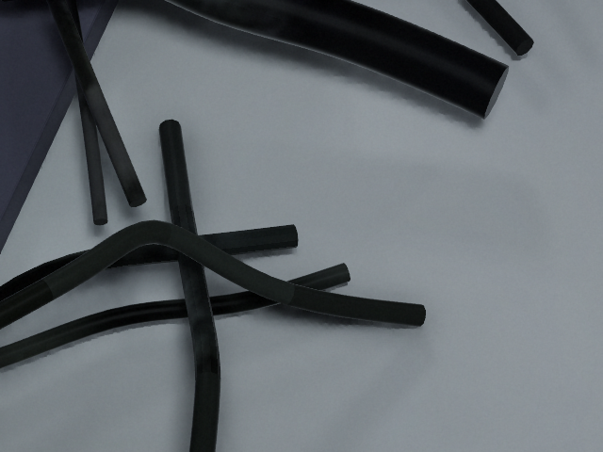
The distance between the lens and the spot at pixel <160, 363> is 718 mm.
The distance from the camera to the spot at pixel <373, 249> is 740 mm.
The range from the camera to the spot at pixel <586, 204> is 748 mm.
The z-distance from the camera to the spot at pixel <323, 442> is 701 mm.
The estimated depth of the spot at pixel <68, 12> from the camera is 742 mm.
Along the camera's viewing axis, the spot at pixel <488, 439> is 701 mm out.
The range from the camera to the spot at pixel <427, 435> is 702 mm.
